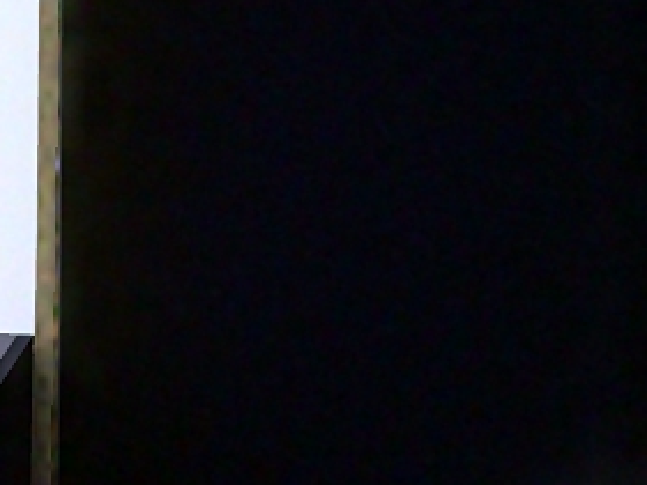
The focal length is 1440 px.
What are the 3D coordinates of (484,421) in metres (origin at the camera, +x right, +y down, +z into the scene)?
(0.016, 0.018, 0.143)

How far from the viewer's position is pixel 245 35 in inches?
5.61

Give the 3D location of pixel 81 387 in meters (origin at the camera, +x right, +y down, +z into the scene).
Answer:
(-0.024, 0.015, 0.145)

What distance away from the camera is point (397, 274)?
14.3 centimetres

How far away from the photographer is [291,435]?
144mm

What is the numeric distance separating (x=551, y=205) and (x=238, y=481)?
42mm

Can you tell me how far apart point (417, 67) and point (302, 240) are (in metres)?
0.020

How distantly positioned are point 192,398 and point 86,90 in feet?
0.106

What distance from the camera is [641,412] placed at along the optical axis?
0.467ft

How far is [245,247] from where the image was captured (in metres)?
0.143

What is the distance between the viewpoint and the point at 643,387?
142 mm

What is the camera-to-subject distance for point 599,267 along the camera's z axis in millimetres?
142

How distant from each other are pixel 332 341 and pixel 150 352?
0.018 meters

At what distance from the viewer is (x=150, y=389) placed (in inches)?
5.68

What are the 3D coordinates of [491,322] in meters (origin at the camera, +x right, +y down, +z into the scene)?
(0.017, 0.008, 0.143)

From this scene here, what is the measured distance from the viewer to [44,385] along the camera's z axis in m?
0.146

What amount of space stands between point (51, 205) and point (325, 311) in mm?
29
